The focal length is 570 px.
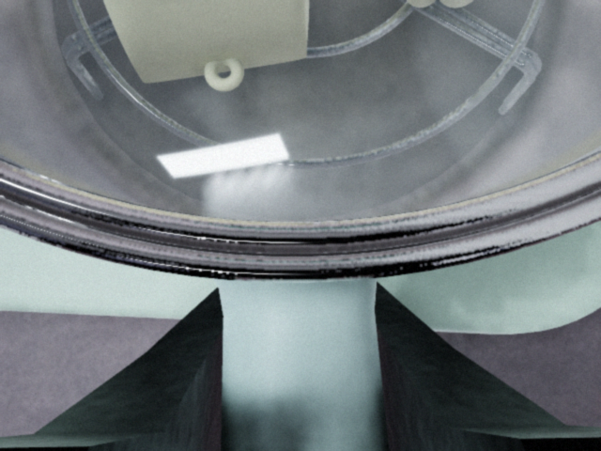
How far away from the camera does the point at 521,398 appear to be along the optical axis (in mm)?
81

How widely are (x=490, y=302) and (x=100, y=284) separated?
102 millimetres

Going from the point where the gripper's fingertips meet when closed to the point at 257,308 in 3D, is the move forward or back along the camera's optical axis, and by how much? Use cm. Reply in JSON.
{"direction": "back", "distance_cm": 4.8}

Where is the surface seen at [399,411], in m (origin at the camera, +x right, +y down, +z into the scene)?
(0.016, 0.030, 0.092)

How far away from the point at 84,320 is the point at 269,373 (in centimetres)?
14.4

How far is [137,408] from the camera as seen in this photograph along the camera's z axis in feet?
0.26

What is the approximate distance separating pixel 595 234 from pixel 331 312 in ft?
0.32

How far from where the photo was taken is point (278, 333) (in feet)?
0.27

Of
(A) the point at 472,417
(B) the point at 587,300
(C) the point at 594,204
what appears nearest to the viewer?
(C) the point at 594,204

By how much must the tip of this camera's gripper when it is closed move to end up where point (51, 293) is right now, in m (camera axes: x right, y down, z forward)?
(-0.065, 0.002, 0.017)

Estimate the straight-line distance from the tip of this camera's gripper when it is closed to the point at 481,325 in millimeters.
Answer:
51

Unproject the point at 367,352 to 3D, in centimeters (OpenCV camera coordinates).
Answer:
(1.0, 1.9, 8.6)

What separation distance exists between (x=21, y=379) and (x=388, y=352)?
0.525 ft

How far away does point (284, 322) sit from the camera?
0.08 m

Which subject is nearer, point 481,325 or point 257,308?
point 257,308

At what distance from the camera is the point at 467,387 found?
0.273ft

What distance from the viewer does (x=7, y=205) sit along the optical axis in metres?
0.06

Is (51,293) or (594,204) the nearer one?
(594,204)

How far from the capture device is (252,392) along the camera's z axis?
8.2cm

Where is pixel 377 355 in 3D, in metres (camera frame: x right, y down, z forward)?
(0.012, 0.021, 0.090)

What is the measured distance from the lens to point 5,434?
0.20 meters

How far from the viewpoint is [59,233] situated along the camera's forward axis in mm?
54

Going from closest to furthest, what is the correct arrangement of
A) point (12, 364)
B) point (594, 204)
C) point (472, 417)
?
point (594, 204), point (472, 417), point (12, 364)

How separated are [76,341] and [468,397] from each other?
16.2cm

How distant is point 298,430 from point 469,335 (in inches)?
5.39

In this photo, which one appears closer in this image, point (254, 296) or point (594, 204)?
point (594, 204)

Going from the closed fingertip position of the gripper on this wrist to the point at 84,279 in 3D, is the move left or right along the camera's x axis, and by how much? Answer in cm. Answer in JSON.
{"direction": "left", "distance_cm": 5.6}
